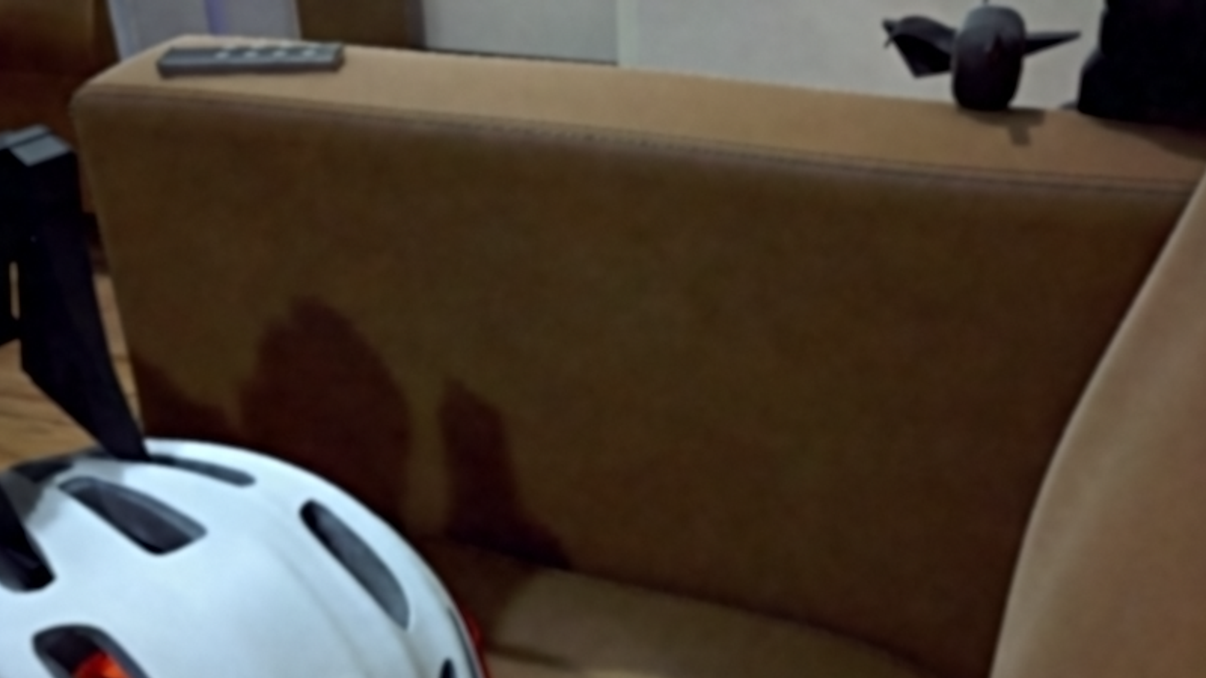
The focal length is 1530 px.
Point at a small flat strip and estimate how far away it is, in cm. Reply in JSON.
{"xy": [196, 65], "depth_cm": 78.5}
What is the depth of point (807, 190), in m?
0.684
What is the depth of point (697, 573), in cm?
82.9
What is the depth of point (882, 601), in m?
0.797
